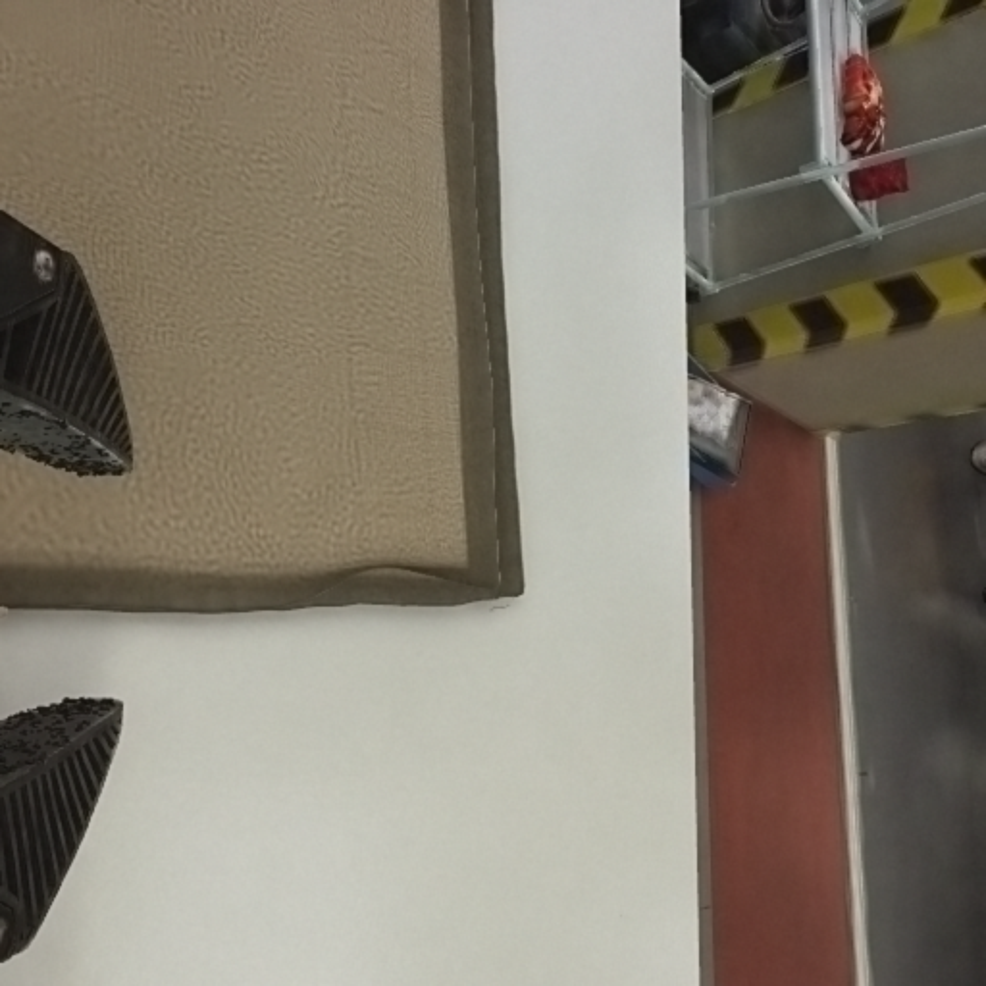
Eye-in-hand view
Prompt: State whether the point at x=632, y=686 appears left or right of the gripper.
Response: right

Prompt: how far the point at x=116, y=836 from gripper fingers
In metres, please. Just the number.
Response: 0.084

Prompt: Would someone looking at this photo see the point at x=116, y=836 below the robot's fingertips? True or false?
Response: True

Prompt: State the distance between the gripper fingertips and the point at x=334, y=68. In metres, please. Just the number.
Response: 0.215

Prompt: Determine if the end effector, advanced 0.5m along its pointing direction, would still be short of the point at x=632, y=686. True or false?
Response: False

